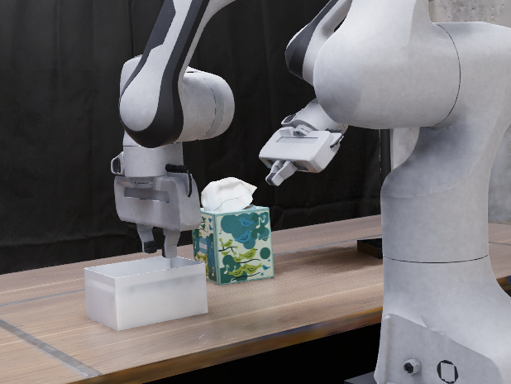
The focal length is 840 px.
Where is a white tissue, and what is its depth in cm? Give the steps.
Position in the image: (231, 187)
Edges: (201, 194), (251, 194)
Span in the image = 251 - 201 = 50 px
True span ≈ 9.4 cm
Depth = focal length * true span / span in the image = 840 * 9.4 / 50 = 157.9 cm
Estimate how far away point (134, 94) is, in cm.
109.5
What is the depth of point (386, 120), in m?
0.850
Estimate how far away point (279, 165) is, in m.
1.571
